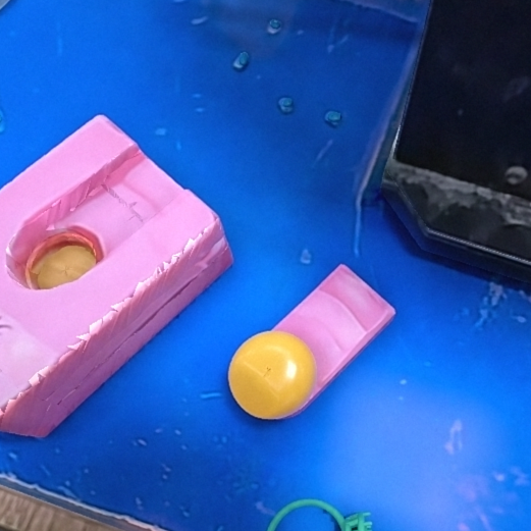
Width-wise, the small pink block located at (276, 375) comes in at 2 centimeters.
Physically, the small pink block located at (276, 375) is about 5 centimeters in length.
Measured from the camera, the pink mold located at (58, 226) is 13 centimeters away.
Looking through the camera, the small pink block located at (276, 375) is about 12 centimeters away.
